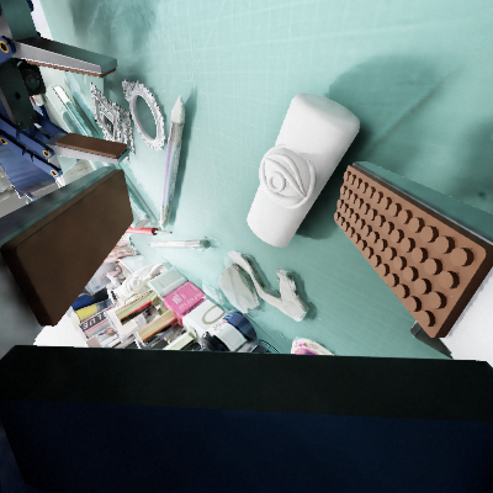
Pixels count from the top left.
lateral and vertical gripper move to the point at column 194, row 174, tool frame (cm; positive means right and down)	[-2.5, 1.8]
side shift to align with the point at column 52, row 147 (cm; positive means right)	-14.6
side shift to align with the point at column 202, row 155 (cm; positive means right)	-1.7
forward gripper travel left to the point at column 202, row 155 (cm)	7.0
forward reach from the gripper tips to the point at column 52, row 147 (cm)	11.4
